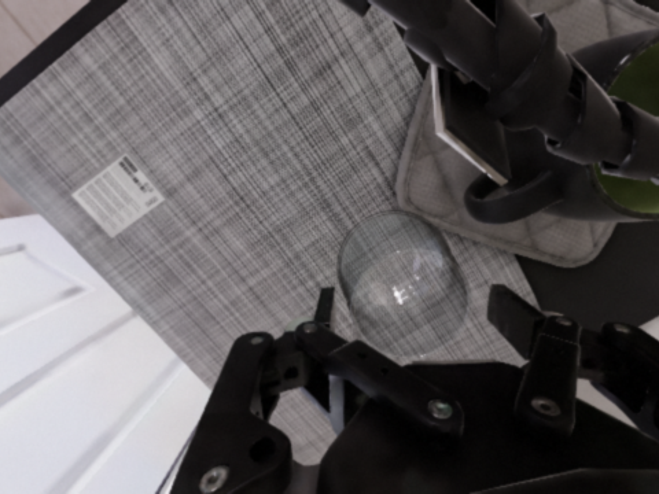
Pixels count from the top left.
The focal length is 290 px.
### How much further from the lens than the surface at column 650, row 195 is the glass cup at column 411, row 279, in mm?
99 millimeters

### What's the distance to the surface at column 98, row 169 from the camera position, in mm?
265 millimeters

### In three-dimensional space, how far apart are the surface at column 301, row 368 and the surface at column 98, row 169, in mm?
262 millimeters

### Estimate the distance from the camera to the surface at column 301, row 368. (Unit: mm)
109 millimeters

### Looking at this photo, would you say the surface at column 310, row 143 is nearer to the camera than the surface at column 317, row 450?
yes

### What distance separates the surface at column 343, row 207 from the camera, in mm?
257 millimeters

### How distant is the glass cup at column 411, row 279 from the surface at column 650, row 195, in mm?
168 millimeters

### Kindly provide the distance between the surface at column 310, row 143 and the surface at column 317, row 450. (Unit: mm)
330 millimeters

